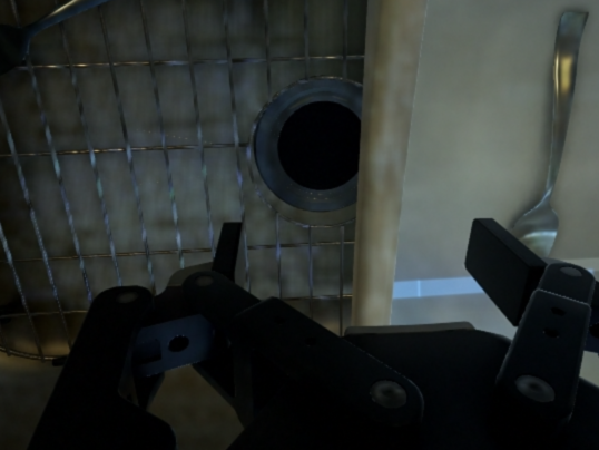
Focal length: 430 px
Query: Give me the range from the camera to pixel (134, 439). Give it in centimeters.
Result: ~7.0 centimeters
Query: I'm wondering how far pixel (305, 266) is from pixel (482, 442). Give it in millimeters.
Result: ~327 millimeters
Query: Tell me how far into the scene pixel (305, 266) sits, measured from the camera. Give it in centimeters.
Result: ~39.7 centimeters
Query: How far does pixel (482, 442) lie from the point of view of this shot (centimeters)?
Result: ~7.1 centimeters
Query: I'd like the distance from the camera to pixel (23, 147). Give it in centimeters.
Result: ~33.1 centimeters
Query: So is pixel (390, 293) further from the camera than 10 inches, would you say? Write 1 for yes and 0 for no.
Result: 0
